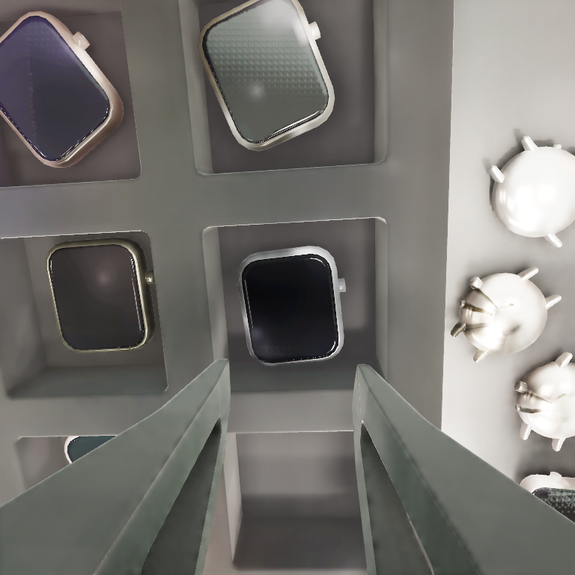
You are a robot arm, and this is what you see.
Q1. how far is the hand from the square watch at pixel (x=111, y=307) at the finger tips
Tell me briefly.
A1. My estimate: 0.086 m.

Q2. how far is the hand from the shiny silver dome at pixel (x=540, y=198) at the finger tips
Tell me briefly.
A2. My estimate: 0.150 m.

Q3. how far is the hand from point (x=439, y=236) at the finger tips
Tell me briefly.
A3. My estimate: 0.066 m.

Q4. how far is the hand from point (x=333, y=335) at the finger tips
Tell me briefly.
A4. My estimate: 0.052 m.

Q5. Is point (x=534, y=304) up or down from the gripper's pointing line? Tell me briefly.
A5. Go down.

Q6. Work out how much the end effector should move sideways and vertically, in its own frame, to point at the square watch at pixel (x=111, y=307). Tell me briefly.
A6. Move 0.069 m left and 0.010 m down.

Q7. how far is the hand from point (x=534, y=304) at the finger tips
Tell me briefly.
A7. My estimate: 0.147 m.

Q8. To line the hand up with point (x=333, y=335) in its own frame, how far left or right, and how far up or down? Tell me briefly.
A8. The gripper should go 0.015 m right and 0.018 m down.

